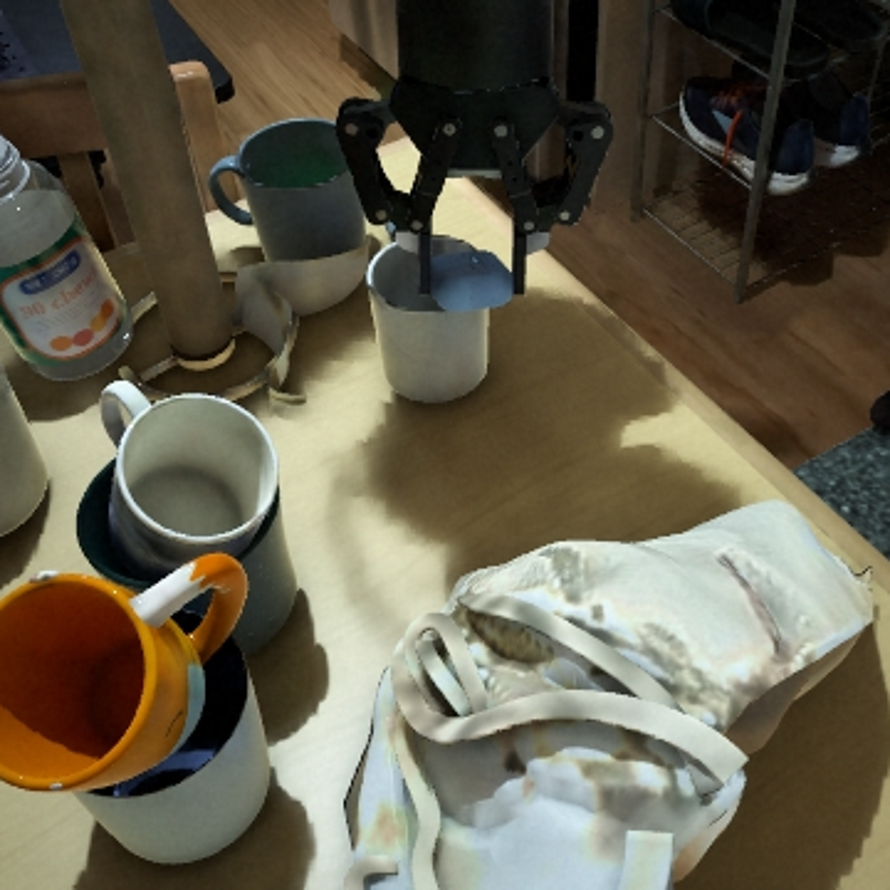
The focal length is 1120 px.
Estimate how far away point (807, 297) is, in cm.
194.2
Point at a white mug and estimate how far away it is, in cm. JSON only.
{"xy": [213, 458], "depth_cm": 60.9}
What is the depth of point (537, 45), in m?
0.52
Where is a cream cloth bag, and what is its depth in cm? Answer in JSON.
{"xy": [495, 789], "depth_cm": 48.2}
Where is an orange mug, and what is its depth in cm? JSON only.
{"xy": [107, 686], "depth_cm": 52.7}
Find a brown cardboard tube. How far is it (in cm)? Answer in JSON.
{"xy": [134, 55], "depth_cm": 60.3}
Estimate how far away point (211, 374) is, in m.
0.77
